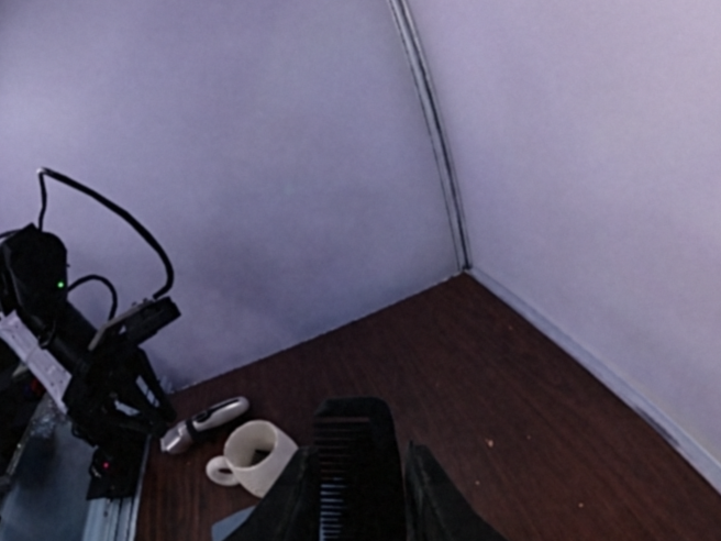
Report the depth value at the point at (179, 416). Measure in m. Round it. About 0.56 m
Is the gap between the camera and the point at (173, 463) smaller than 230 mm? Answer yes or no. No
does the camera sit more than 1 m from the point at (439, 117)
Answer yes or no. No
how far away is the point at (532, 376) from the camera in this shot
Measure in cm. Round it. About 43 cm
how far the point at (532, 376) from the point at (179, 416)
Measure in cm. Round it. About 61 cm
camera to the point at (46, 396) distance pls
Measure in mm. About 734 mm
